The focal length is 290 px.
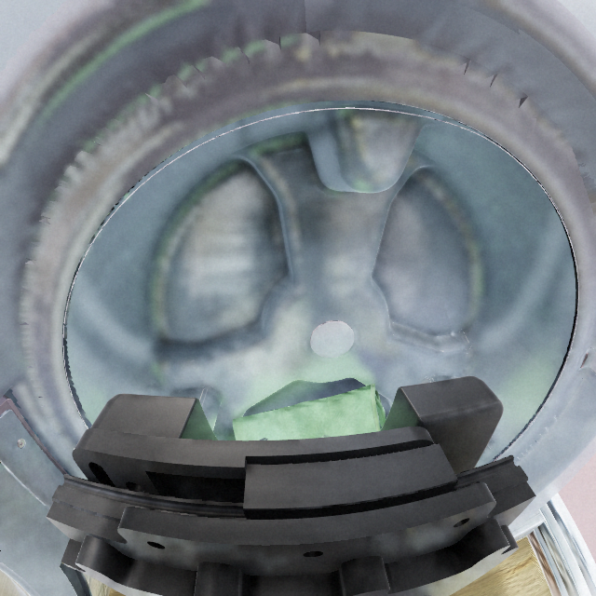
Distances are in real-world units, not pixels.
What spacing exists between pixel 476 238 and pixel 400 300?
0.208ft

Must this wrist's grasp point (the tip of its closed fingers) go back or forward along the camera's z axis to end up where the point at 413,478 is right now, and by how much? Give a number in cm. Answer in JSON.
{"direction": "back", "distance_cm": 11.6}

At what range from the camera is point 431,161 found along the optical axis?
12.2 cm

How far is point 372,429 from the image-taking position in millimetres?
163

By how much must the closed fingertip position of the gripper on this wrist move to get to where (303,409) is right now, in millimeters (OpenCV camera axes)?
(5, -6, 36)

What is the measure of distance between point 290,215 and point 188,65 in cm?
9.7

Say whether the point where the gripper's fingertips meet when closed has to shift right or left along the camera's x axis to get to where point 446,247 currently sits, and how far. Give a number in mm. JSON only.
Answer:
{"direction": "right", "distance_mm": 94}

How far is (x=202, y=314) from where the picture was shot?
0.17 m

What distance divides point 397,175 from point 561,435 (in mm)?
167

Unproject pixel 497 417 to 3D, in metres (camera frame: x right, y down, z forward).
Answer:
(0.039, 0.023, 0.044)

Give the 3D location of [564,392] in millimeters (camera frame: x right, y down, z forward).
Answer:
(141, 50, 104)

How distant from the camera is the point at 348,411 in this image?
17.5 centimetres

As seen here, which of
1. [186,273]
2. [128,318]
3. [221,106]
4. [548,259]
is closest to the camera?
[221,106]

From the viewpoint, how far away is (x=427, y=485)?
0.102 feet

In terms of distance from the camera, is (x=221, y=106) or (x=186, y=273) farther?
(x=186, y=273)

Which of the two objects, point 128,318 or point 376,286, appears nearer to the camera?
point 128,318

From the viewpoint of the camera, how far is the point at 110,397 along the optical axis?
119 mm

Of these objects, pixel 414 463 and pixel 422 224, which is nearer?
pixel 414 463

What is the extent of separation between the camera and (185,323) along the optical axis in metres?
0.18

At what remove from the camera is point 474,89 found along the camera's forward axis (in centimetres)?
4.8

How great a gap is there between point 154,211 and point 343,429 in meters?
0.16

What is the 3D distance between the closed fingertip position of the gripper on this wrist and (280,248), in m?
0.11

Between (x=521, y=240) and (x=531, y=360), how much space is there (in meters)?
0.07

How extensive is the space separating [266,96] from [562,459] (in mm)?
210

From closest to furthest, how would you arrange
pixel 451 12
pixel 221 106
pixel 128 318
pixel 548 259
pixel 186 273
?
pixel 451 12, pixel 221 106, pixel 548 259, pixel 128 318, pixel 186 273

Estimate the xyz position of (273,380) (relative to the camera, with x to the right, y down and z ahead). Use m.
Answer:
(-0.016, 0.052, 0.181)

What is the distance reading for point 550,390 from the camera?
11.2cm
